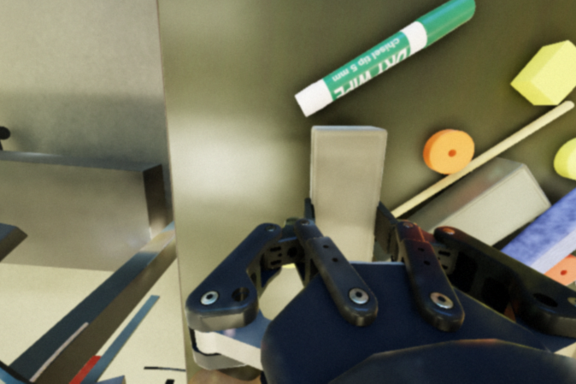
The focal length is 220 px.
The three-part move needed to put the fingertips on the yellow block at (538, 88) is 13.1cm right, 8.7cm up and 0.9cm forward.
Getting the TCP in line with the orange disc at (460, 147) takes 9.1cm right and 4.6cm up.
